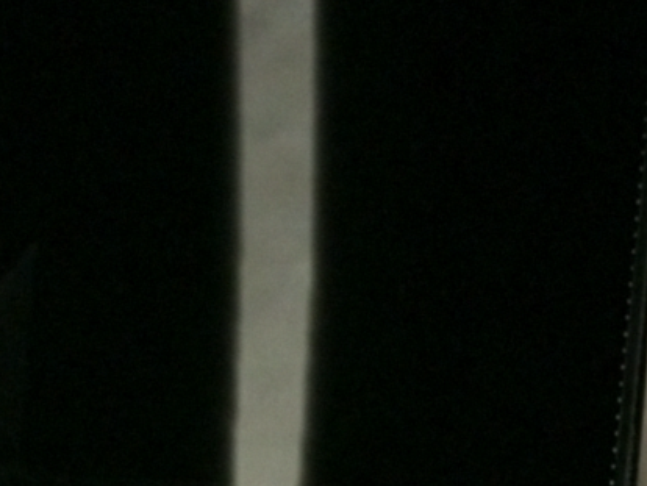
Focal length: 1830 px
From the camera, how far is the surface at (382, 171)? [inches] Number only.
5.3
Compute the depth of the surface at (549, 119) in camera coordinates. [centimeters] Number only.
13.4
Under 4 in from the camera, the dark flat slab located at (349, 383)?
no
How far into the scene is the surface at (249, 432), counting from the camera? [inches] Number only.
5.6
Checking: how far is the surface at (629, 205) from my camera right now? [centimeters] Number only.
13.6
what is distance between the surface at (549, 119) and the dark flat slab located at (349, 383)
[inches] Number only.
1.0
